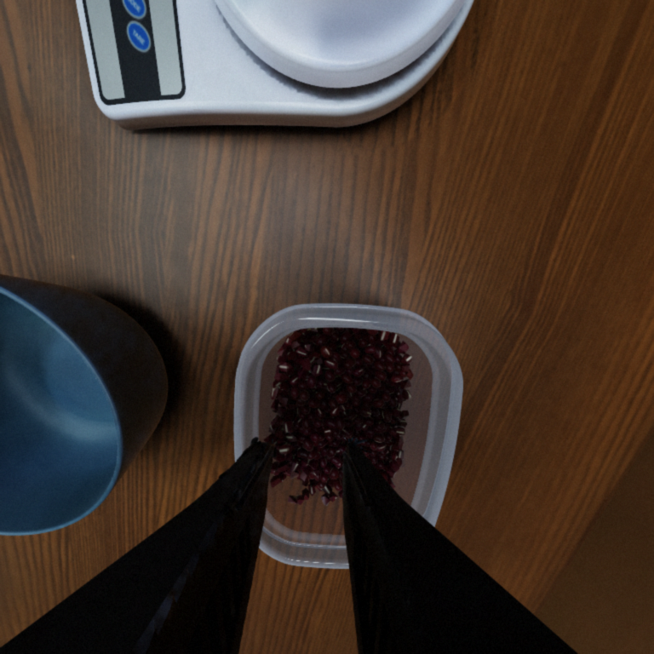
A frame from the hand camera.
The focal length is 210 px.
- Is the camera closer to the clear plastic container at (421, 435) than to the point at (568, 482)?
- yes
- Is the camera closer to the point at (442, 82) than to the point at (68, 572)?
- yes
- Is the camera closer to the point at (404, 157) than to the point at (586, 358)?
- yes
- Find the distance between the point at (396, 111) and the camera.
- approximately 0.140 m
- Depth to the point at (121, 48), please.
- approximately 0.118 m
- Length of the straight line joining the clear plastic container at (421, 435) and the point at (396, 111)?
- approximately 0.211 m
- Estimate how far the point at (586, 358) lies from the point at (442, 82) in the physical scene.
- approximately 0.241 m
